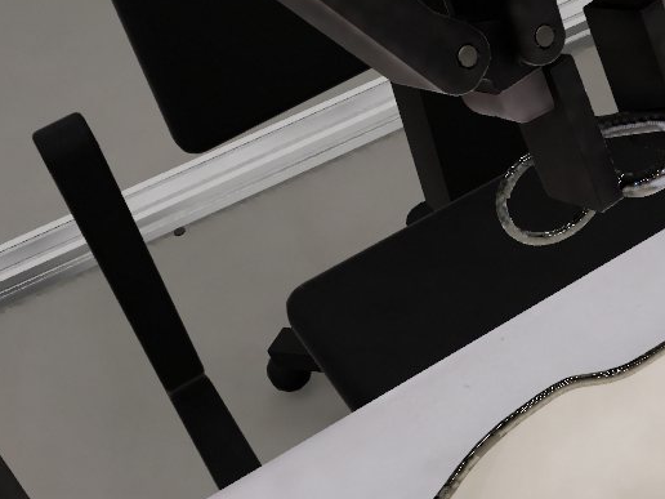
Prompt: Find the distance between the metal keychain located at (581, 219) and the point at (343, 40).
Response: around 9.3 cm

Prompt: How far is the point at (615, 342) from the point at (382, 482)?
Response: around 10.6 cm

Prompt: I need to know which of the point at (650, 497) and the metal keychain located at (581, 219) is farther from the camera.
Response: the point at (650, 497)

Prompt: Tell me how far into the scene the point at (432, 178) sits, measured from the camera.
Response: around 101.9 cm

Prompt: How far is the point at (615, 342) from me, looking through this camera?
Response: around 48.2 cm

